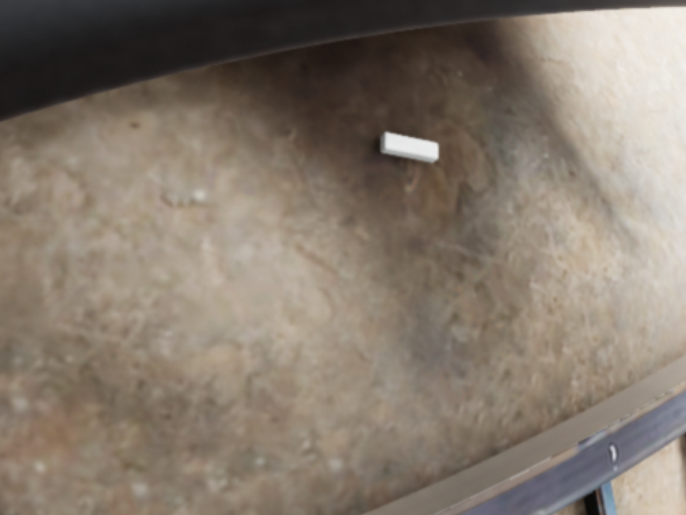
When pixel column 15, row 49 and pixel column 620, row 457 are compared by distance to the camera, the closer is pixel column 15, row 49.
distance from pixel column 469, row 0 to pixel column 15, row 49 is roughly 5.8in
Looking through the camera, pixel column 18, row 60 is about 5.7in away.
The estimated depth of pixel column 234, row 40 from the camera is 7.2in.
